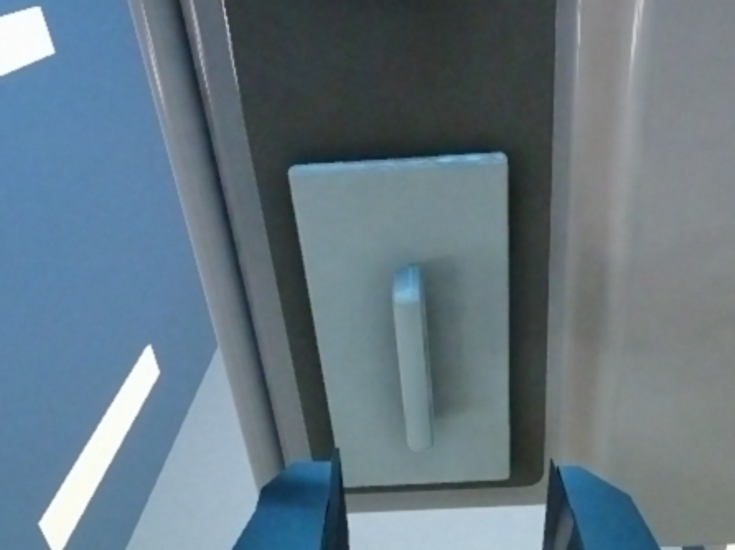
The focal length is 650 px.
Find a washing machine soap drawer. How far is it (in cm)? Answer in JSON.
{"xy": [426, 226], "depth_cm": 15.3}
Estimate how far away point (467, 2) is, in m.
0.134
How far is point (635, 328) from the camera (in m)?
0.154
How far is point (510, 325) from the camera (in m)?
0.172
